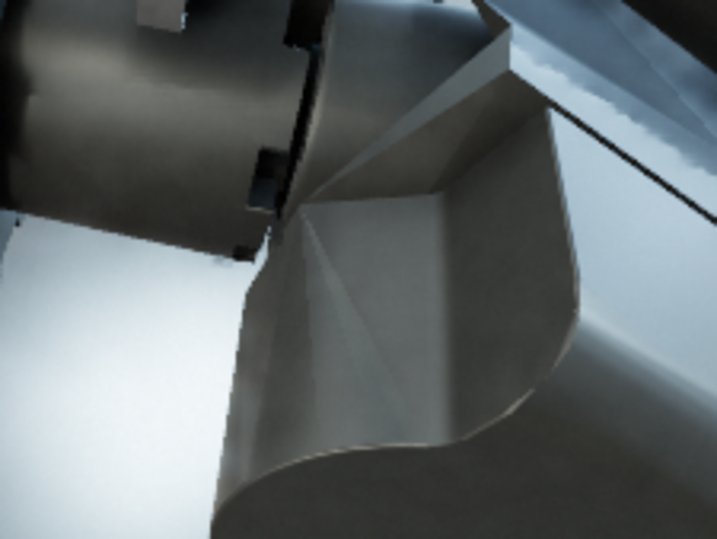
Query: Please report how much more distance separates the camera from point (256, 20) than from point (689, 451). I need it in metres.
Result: 0.054 m.
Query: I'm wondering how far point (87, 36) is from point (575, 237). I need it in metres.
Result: 0.090 m.
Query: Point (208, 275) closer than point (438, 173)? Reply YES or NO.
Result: NO.
